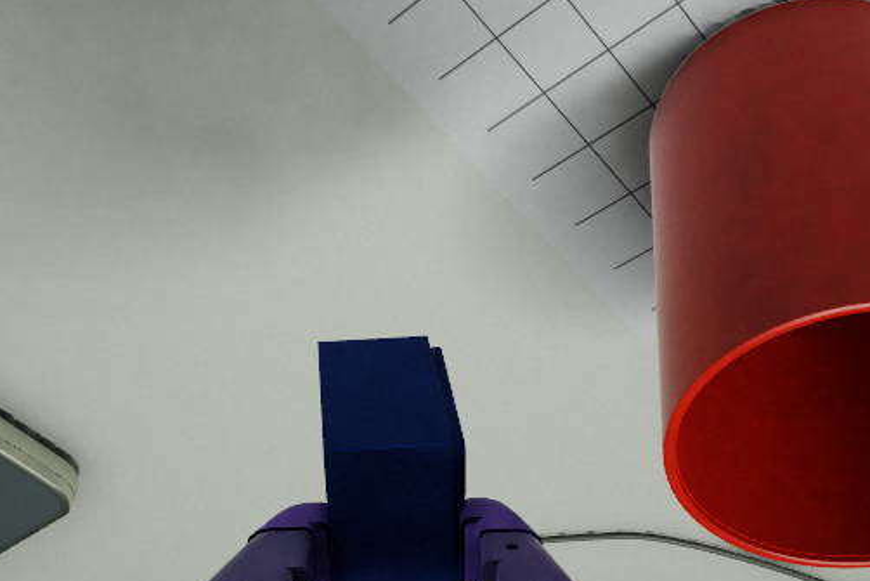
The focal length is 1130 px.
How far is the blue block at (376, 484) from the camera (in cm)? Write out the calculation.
True size ≈ 1.9 cm
Endpoints: (326, 488), (465, 479)
Size in pixels = √((465 − 326)² + (488 − 479)²) = 139 px
Depth = focal length × true size / size in pixels = 1130 × 1.9 / 139 = 15.4 cm
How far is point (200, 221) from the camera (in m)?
0.293
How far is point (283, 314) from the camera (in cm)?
31.4
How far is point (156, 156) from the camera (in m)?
0.280
